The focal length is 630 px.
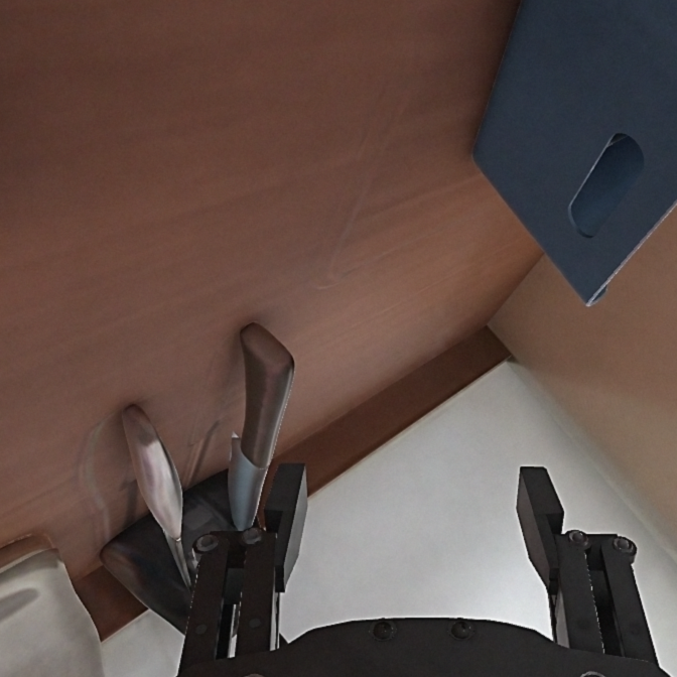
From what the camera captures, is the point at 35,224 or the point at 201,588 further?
the point at 35,224

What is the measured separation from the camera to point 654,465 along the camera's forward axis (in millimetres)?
696

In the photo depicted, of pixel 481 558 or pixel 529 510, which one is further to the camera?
pixel 481 558

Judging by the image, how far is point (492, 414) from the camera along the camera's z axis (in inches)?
30.30

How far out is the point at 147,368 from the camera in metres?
0.324

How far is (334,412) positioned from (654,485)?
38.2 cm

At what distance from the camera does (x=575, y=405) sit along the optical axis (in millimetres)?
752

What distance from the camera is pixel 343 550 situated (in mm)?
639

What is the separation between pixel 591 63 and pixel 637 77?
0.023 m

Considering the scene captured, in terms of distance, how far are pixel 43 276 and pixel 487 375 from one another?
0.648 meters

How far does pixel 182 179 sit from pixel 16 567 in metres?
0.289

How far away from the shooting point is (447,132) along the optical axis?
315mm

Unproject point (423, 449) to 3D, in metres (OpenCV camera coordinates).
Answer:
(0.099, 0.125, 0.720)

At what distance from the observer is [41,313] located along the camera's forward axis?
23.9cm

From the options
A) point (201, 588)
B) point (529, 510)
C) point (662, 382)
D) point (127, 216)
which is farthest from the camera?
point (662, 382)

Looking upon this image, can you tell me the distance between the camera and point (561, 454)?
0.766 m

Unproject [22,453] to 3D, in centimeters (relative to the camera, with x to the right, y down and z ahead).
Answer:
(-14.6, 5.3, 31.7)
